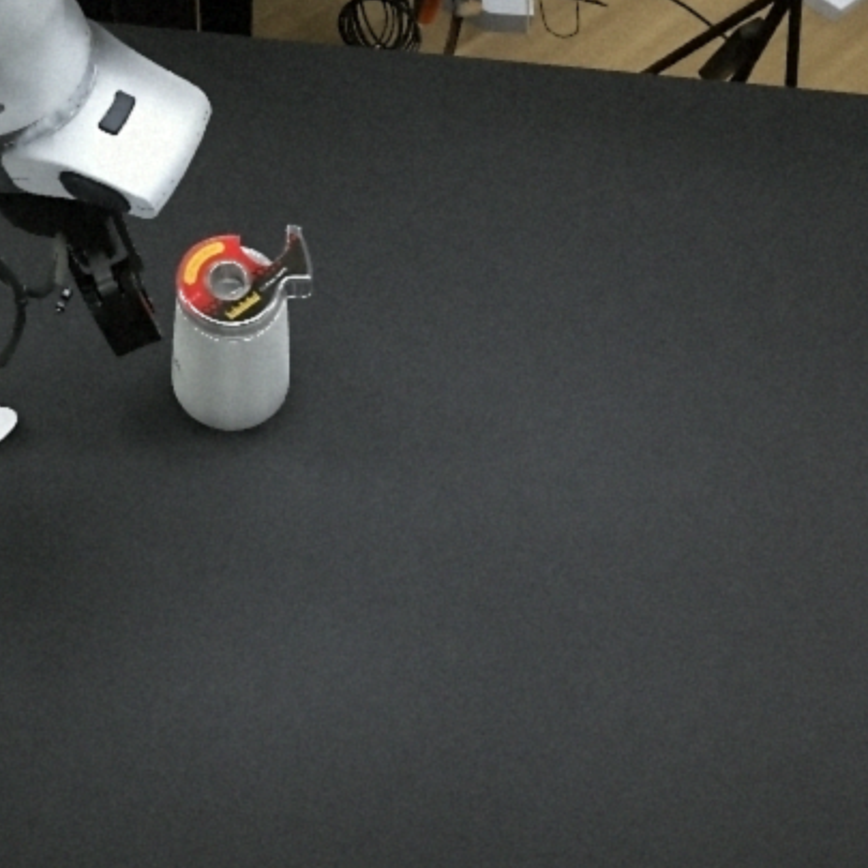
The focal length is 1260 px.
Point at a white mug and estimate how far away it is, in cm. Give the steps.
Location: (213, 380)
Opposite edges: (171, 363), (289, 366)
Apparent span = sqrt((289 - 171)^2 + (366 - 363)^2) = 118 px
Real span ≈ 8.0 cm
Distance from the camera = focal length * real span / apparent span = 1260 * 8.0 / 118 = 85.4 cm
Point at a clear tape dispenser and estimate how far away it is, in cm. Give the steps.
Location: (271, 283)
Opposite edges: (176, 296), (312, 276)
Apparent span = sqrt((312 - 176)^2 + (296 - 276)^2) = 137 px
Real span ≈ 8.7 cm
Distance from the camera = focal length * real span / apparent span = 1260 * 8.7 / 137 = 80.0 cm
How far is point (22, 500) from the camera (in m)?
0.876
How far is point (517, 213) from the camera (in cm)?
101.7
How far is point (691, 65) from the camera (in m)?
2.066
